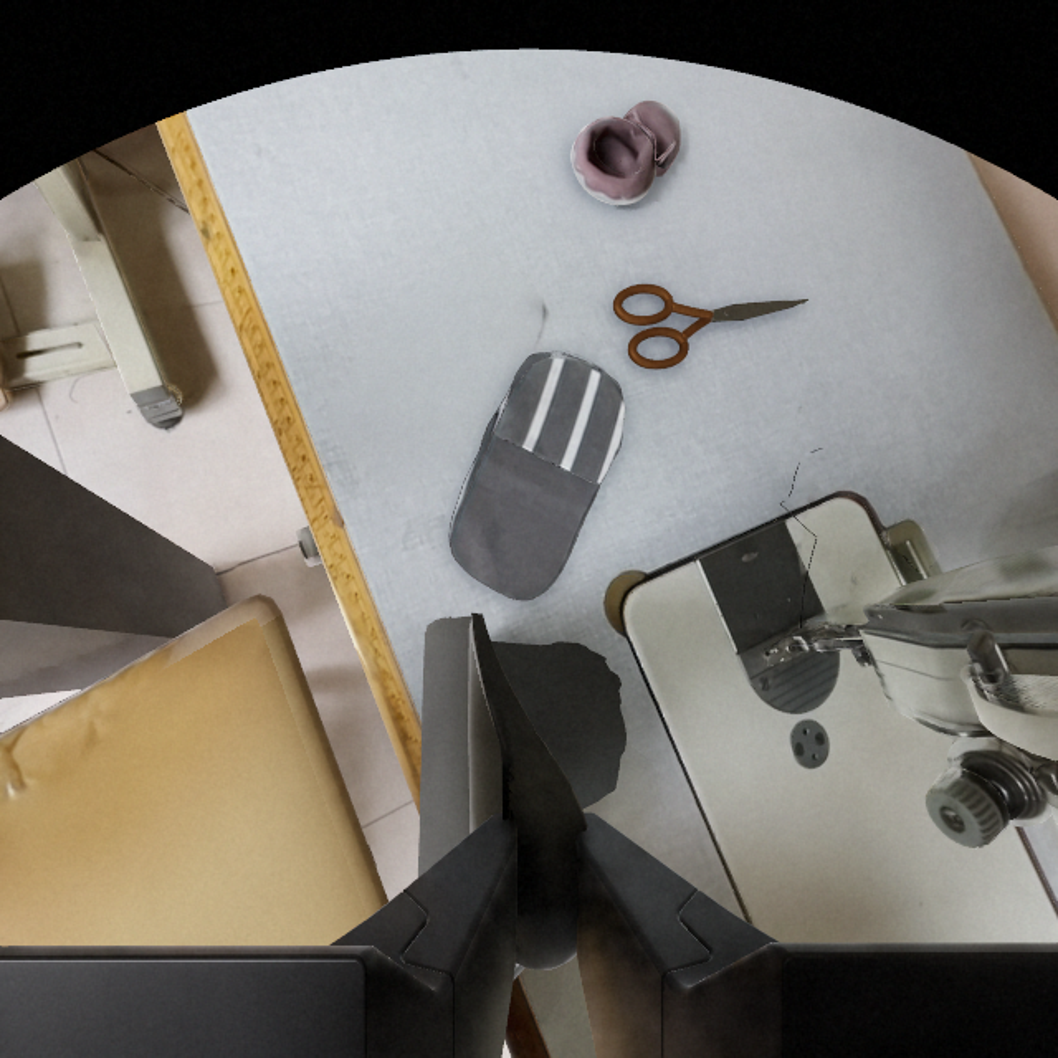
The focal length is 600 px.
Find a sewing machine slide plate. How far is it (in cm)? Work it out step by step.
Location: (752, 605)
Edges: (739, 536), (780, 630)
Apparent span = sqrt((780 - 739)**2 + (630 - 536)**2) = 103 px
Real span ~ 5.9 cm
Distance from the camera = focal length * real span / apparent span = 600 * 5.9 / 103 = 34.4 cm
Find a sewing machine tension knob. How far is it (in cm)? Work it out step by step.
Location: (984, 809)
Edges: (942, 832), (990, 783)
Apparent span = sqrt((990 - 942)**2 + (832 - 783)**2) = 69 px
Real span ~ 2.3 cm
Distance from the camera = focal length * real span / apparent span = 600 * 2.3 / 69 = 20.0 cm
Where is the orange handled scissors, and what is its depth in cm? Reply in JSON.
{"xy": [751, 311], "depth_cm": 38.2}
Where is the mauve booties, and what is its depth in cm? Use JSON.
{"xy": [607, 142], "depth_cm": 37.9}
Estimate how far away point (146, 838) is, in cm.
46.8
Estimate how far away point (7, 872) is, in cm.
43.9
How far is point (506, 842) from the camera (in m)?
0.087
